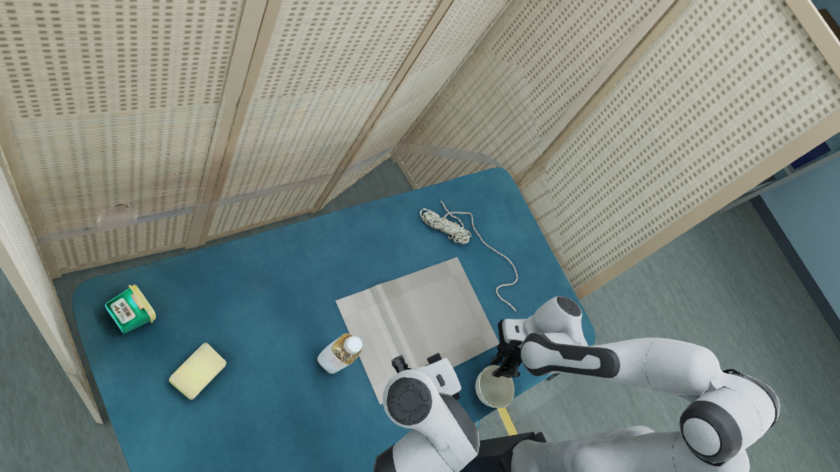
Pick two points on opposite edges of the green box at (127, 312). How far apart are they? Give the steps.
Actual size ≈ 8.1 cm
Edges: (117, 296), (137, 327)
Size in the image = √((137 − 117)² + (327 − 296)²) = 37 px
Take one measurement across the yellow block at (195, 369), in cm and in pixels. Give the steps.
Actual size ≈ 7.2 cm
Edges: (186, 360), (209, 383)
Size in the image = √((209 − 186)² + (383 − 360)²) = 33 px
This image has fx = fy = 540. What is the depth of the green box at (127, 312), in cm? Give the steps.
Distance = focal length × actual size ÷ size in the image = 540 × 8.1 ÷ 37 = 118.2 cm
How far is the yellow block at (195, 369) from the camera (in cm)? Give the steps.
Distance = focal length × actual size ÷ size in the image = 540 × 7.2 ÷ 33 = 117.8 cm
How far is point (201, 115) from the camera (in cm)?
134.3
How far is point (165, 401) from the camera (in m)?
1.185
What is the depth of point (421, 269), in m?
1.630
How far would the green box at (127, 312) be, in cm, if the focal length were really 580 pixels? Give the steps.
Distance = focal length × actual size ÷ size in the image = 580 × 8.1 ÷ 37 = 127.0 cm
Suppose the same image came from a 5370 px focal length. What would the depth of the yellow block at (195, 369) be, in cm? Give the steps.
Distance = focal length × actual size ÷ size in the image = 5370 × 7.2 ÷ 33 = 1171.6 cm
